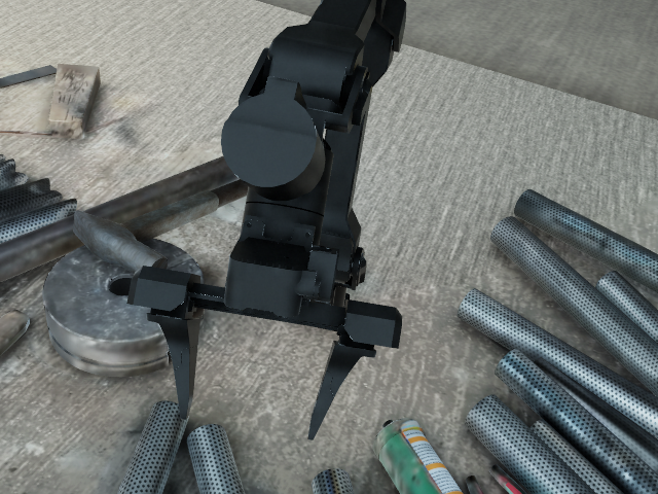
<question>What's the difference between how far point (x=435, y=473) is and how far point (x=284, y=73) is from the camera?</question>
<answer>22cm</answer>
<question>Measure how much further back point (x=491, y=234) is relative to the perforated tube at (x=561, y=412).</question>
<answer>28cm</answer>
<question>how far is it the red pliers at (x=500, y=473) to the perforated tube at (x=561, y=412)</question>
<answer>10cm</answer>
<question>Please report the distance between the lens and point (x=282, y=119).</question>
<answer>46cm</answer>
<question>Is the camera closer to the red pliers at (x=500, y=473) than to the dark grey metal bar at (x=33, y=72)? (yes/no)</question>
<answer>yes</answer>
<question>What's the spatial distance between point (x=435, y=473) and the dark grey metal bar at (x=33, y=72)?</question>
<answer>104cm</answer>
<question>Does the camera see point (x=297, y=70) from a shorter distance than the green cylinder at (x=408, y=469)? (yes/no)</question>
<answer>yes</answer>
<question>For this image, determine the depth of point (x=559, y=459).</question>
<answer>79cm</answer>
